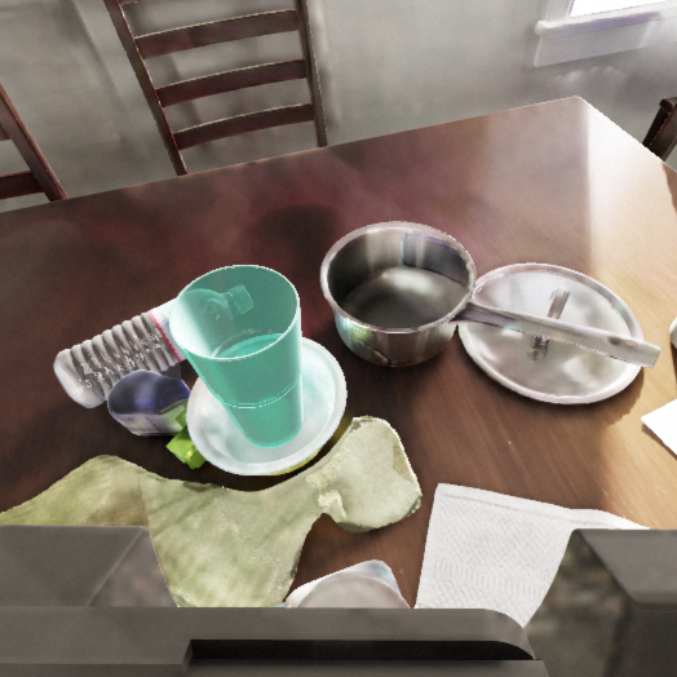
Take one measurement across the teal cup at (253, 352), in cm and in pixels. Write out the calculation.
Physical size ≈ 8.3 cm
Opposite edges: (205, 386), (300, 320)
Apparent size = √((300 − 205)² + (386 − 320)²) = 116 px
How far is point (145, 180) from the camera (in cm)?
125.6
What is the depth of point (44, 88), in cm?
102.5
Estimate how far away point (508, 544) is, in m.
0.346
